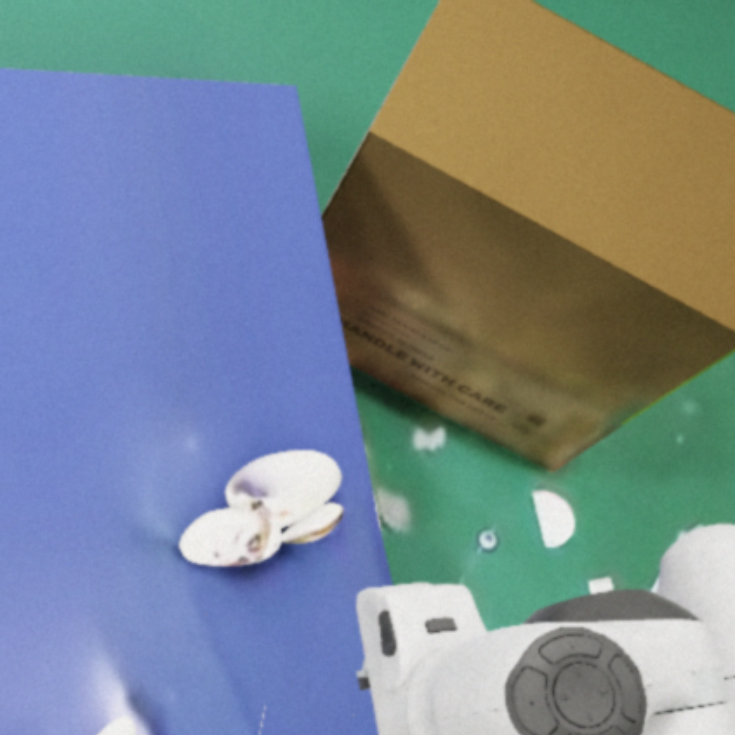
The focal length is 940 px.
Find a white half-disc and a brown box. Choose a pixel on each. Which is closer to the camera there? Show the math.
White half-disc: at (558, 522), depth ≈ 199.9 cm
Brown box: at (459, 225), depth ≈ 158.5 cm
Compare the depths: 158.5 < 199.9
Answer: brown box
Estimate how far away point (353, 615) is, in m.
1.091
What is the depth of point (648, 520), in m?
2.061
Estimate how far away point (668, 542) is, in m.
2.050
